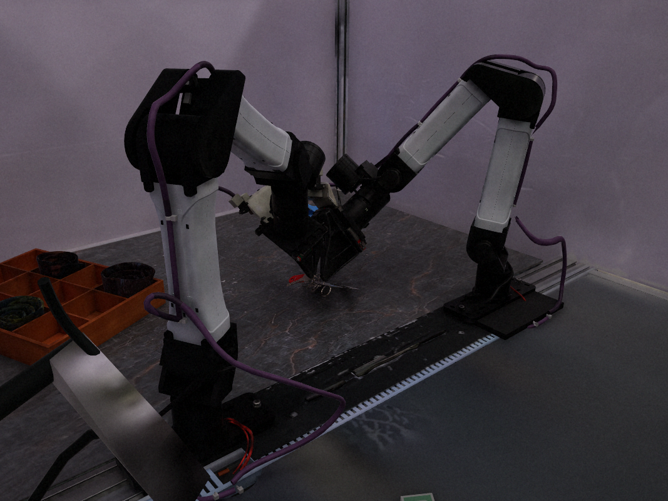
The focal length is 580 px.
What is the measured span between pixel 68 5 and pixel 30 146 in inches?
11.97

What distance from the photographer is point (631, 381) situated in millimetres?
889

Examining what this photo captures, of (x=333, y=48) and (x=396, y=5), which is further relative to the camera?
(x=333, y=48)

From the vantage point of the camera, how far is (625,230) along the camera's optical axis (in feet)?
3.969

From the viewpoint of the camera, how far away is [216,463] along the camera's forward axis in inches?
28.14

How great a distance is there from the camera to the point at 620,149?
3.858ft

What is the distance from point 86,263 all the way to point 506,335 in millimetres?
806

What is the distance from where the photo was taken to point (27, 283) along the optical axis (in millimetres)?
1108

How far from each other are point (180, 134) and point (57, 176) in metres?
0.854

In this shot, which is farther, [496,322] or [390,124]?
[390,124]

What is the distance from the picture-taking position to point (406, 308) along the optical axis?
3.587ft

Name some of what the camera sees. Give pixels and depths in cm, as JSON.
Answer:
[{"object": "dark coiled strip", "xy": [15, 310], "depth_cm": 97.3}]

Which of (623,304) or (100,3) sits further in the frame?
(100,3)

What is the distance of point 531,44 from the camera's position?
1.260 meters

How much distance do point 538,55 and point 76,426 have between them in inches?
44.14

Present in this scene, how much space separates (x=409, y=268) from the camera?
4.115ft

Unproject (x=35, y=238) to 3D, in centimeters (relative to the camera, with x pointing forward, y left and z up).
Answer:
(130.0, 67.6, 2.6)

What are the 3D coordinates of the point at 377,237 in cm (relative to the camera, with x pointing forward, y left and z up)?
(141.8, -10.4, 3.1)
